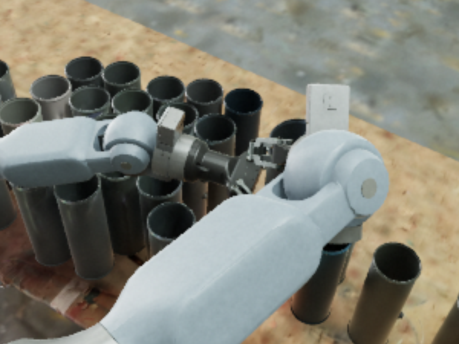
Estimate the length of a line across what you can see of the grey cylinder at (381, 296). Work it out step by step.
Physical span: about 8.1 cm
Opposite edges: (361, 289), (403, 304)
Span in the image = sqrt((403 - 361)^2 + (304 - 289)^2) = 45 px
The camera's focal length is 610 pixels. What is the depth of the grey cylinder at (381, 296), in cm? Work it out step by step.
Depth = focal length * physical span / span in the image = 610 * 8.1 / 45 = 109.8 cm
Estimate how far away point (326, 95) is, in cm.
63.4
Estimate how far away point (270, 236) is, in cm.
49.4
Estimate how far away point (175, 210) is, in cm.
116.9
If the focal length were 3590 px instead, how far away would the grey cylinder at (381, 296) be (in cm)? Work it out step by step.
Depth = focal length * physical span / span in the image = 3590 * 8.1 / 45 = 646.2 cm
